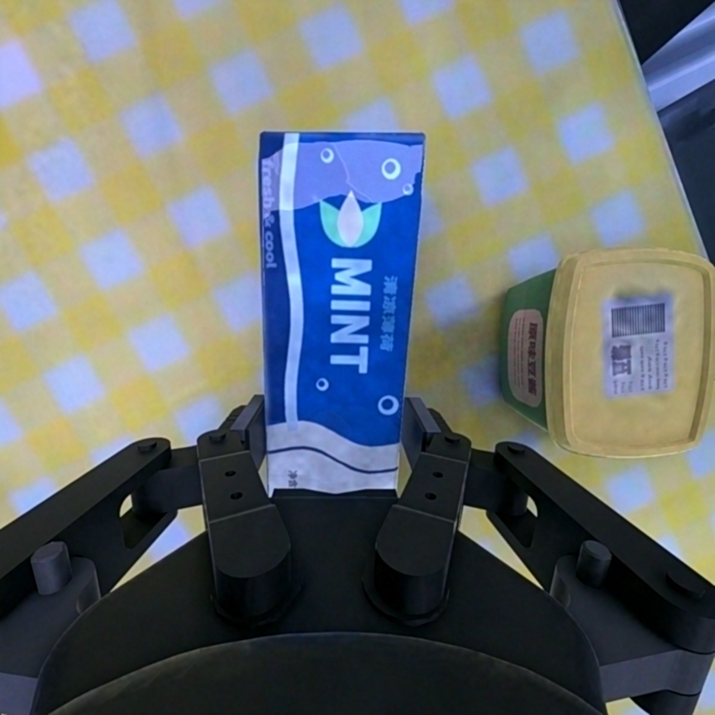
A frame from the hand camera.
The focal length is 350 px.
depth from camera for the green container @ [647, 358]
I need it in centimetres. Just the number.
14.7

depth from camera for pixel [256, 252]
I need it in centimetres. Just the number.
19.9

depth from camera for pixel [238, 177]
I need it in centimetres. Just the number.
19.4

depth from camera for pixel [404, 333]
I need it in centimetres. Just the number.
12.9

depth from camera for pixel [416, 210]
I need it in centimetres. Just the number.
11.7

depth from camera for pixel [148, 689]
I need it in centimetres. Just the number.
2.4

